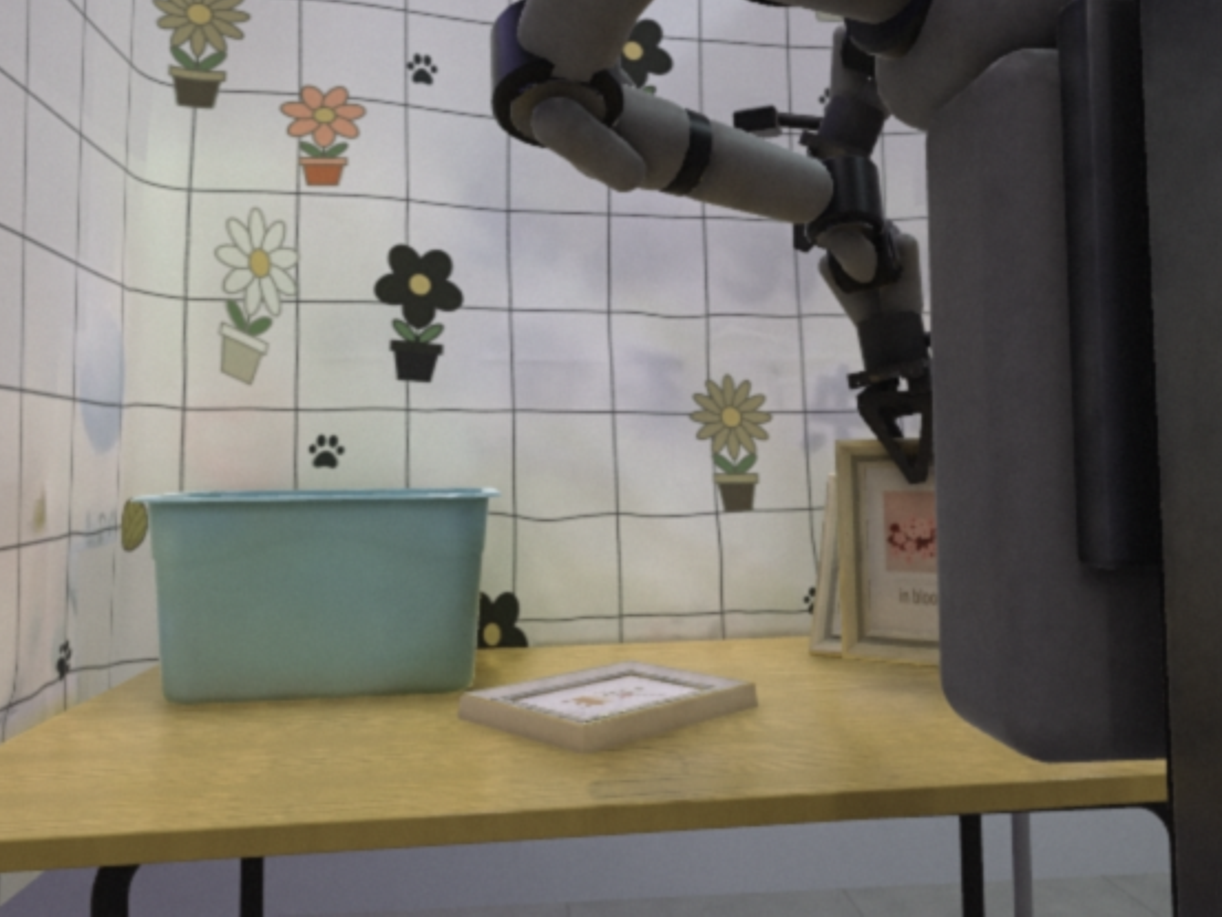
Input: Give me the width of the blue plastic storage tub, please.
Output: 17.9 cm
Input: What's the real length of the blue plastic storage tub, longest dimension?
Output: I'd say 27.1 cm.
Input: the depth at the blue plastic storage tub?
Output: Maybe 90.2 cm.
